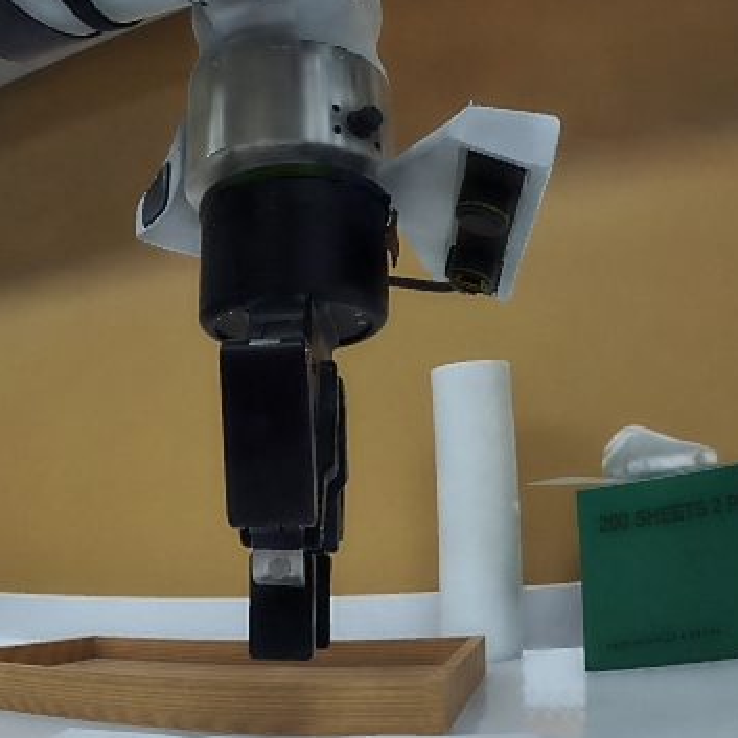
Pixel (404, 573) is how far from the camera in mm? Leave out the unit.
669
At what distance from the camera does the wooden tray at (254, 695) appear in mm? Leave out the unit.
347
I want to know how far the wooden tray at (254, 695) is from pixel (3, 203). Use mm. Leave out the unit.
773
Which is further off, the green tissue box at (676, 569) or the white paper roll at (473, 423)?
white paper roll
